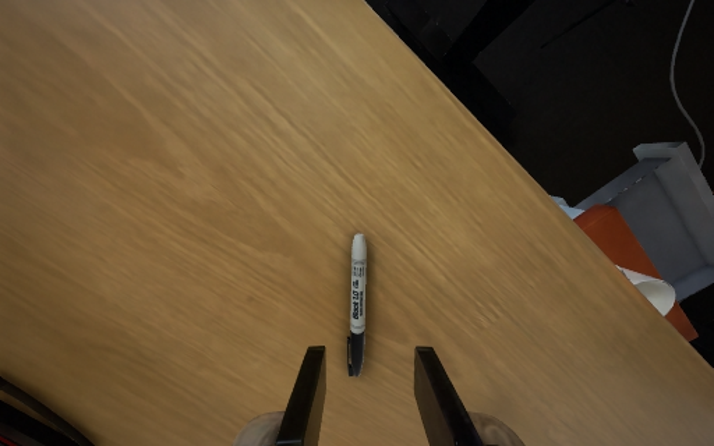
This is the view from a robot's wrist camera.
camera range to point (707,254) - 505 millimeters.
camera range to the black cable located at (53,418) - 231 millimeters.
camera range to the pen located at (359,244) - 158 millimeters.
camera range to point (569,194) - 948 millimeters.
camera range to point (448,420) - 58 millimeters.
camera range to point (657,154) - 440 millimeters.
